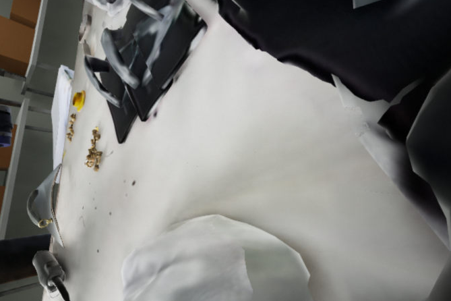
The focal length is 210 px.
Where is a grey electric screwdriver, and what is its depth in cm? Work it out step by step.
Position in the image: (48, 262)
Edges: (39, 279), (59, 265)
Size in the image = √((59 - 39)² + (279 - 265)²) = 24 px
True size ≈ 5.0 cm
Depth = focal length × true size / size in the image = 210 × 5.0 / 24 = 43.8 cm
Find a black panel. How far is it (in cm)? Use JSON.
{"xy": [141, 79], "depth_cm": 30.1}
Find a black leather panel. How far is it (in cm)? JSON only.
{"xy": [47, 185], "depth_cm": 55.6}
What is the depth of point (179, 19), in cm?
25.7
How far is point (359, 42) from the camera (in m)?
0.121
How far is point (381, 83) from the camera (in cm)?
11.2
